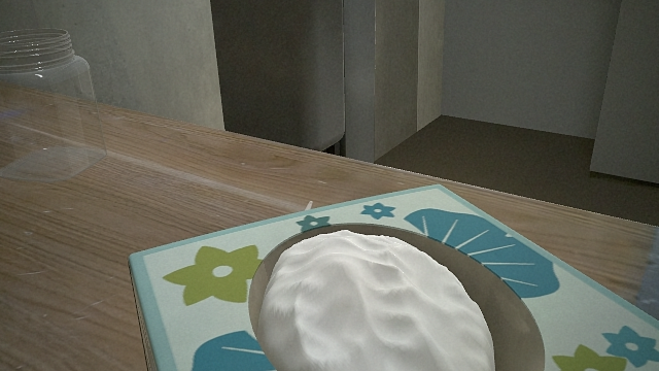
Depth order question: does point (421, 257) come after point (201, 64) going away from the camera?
no
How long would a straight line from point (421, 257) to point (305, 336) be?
4.0 cm
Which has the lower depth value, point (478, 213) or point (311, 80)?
point (478, 213)
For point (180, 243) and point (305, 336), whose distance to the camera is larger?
point (180, 243)
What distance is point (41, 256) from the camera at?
41.6 cm
